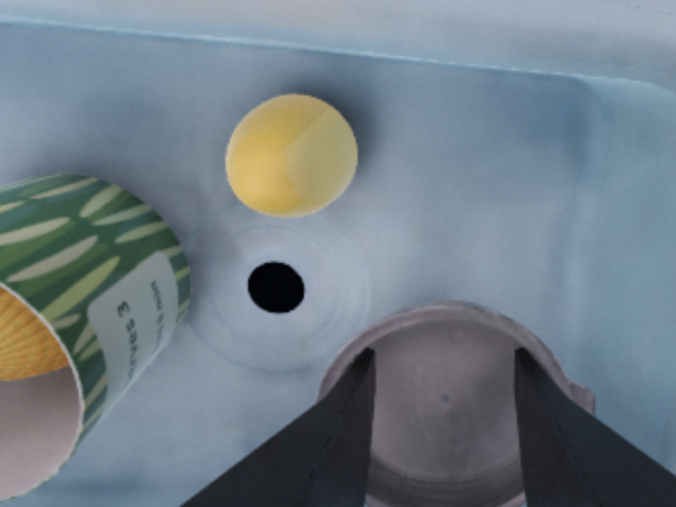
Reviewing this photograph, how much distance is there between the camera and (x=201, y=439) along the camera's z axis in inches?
7.62

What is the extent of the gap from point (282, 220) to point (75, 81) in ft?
0.213

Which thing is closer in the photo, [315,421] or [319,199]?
[315,421]

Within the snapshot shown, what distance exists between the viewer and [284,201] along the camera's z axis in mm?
116

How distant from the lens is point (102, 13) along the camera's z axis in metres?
0.093

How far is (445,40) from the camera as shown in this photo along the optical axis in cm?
8.4

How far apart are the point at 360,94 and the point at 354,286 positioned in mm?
60

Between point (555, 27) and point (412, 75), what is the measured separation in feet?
0.198

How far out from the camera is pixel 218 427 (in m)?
0.191

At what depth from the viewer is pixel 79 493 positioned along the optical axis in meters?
0.205

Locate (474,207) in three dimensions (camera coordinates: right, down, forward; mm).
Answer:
(42, -14, 148)

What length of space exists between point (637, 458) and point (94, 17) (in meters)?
0.118

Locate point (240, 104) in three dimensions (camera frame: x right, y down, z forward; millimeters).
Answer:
(-25, -42, 147)

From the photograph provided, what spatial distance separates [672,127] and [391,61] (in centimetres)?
7.3

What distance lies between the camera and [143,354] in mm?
146

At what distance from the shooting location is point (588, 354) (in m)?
0.144

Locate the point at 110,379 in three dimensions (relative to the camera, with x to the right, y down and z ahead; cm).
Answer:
(-4.8, 2.7, 13.0)

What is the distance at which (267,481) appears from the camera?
86 millimetres

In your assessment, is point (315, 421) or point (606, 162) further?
point (606, 162)

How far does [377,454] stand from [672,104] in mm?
118
